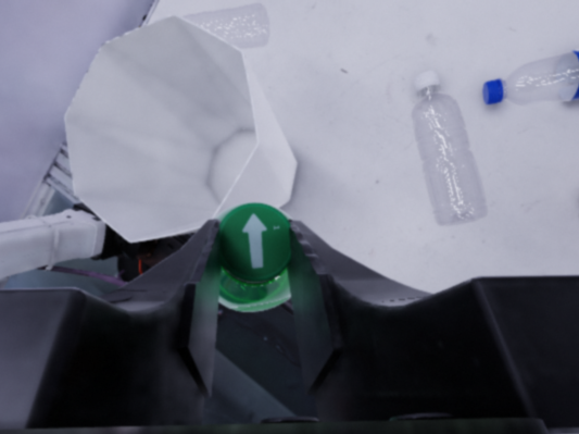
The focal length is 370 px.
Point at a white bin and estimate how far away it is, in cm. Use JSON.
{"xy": [136, 128], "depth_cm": 47.9}
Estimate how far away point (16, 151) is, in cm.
69.6
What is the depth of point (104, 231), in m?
0.51
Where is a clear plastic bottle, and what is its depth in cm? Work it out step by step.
Position in the image: (450, 196)
Edge pixels: (428, 82), (464, 223)
Apparent size = √((464 - 428)² + (223 - 82)²) = 146 px
Physical size ≈ 19.8 cm
Depth = focal length · physical size / apparent size = 370 · 19.8 / 146 = 50.2 cm
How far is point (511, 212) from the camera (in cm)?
50.3
